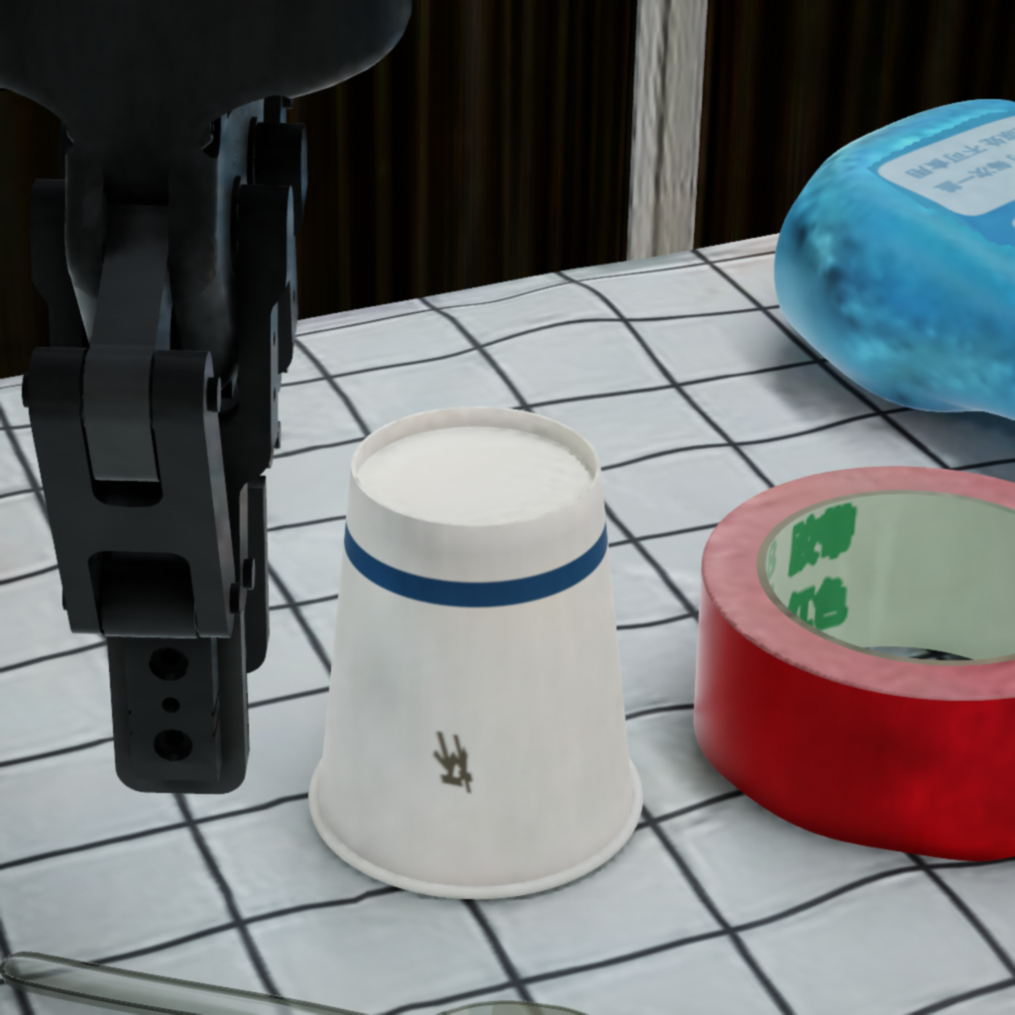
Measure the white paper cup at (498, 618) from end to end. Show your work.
Actual size: about 10.4 cm
Edge pixels: (462, 898), (525, 411)
Size in pixels = sqrt((525 - 462)^2 + (898 - 411)^2) = 491 px
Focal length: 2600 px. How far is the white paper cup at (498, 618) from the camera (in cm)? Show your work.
Depth = focal length * actual size / size in pixels = 2600 * 10.4 / 491 = 55.1 cm
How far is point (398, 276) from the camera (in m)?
1.190
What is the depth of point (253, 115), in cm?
42.3
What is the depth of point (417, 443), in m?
0.549
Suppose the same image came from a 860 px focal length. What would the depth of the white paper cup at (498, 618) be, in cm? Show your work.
Depth = focal length * actual size / size in pixels = 860 * 10.4 / 491 = 18.2 cm
